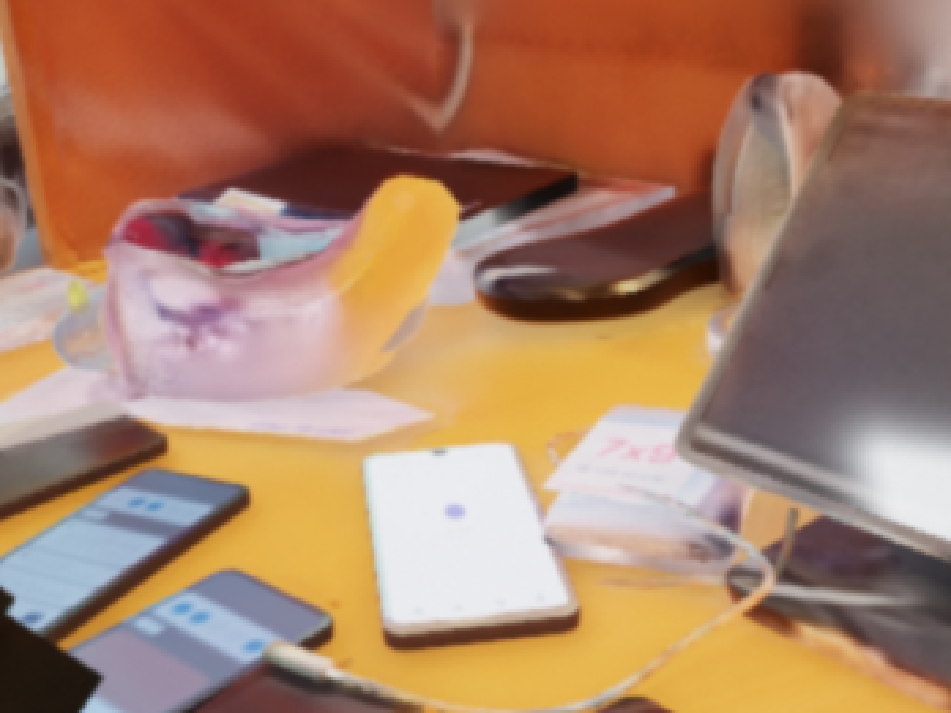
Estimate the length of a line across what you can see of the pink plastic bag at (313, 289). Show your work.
Real size ≈ 19.5 cm
Opposite edges: (101, 310), (434, 278)
Size in the image = √((434 − 101)² + (310 − 278)²) = 335 px
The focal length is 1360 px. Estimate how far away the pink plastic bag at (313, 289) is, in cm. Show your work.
Depth = focal length × real size / size in the image = 1360 × 19.5 / 335 = 79.2 cm
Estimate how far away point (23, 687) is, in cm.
41.3
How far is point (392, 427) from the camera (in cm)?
70.8
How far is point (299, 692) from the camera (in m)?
0.491
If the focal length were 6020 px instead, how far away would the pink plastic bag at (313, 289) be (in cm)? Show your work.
Depth = focal length × real size / size in the image = 6020 × 19.5 / 335 = 350.4 cm
